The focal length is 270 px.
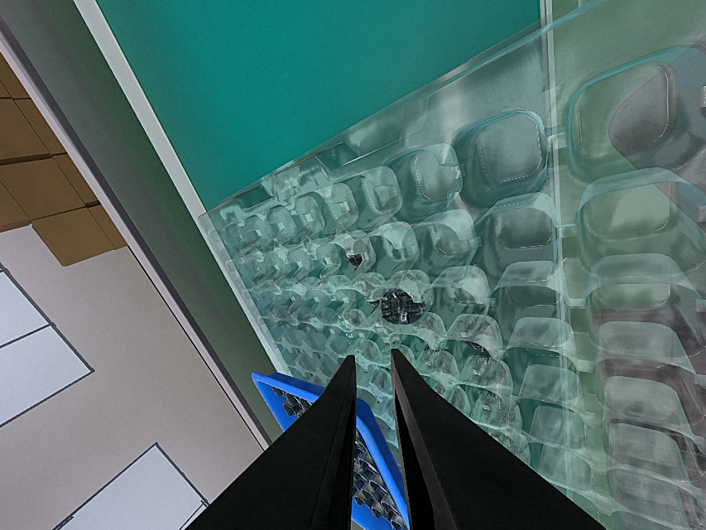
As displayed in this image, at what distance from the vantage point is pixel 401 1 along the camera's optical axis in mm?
106

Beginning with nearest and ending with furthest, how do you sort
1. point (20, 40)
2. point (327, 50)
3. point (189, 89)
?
point (327, 50)
point (189, 89)
point (20, 40)

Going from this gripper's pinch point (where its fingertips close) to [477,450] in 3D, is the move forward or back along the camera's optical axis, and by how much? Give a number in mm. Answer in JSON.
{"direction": "back", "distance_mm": 62}

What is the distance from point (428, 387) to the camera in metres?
0.073

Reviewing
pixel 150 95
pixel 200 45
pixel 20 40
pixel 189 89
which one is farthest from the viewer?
pixel 20 40

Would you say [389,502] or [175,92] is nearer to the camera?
[175,92]

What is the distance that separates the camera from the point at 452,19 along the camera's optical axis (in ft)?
0.326

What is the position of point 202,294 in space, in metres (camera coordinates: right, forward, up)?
(-0.261, 0.484, -0.051)

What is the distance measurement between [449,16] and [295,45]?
0.265 ft

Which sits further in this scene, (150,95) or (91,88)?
(91,88)

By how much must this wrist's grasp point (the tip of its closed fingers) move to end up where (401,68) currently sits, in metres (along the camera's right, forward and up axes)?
(0.013, 0.007, 0.126)

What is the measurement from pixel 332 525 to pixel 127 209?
0.608m

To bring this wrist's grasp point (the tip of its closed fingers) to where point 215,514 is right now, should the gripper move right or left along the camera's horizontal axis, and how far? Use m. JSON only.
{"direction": "left", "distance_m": 0.029}

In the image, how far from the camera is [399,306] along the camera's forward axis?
0.485ft

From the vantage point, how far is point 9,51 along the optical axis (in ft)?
1.415

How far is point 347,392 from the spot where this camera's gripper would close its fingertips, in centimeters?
3.3

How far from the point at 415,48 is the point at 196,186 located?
0.818 feet

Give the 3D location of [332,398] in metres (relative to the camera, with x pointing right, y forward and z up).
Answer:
(-0.005, 0.075, -0.037)

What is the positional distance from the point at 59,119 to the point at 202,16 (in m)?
0.482

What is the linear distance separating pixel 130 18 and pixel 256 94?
14.2 cm

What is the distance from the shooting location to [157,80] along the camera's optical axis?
232 millimetres

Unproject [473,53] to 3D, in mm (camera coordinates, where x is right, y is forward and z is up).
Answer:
(46, 100, 79)

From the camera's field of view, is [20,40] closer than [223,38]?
No

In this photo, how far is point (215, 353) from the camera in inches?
24.90

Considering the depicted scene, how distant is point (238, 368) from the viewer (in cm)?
58.0

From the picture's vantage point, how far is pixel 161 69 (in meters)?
0.221
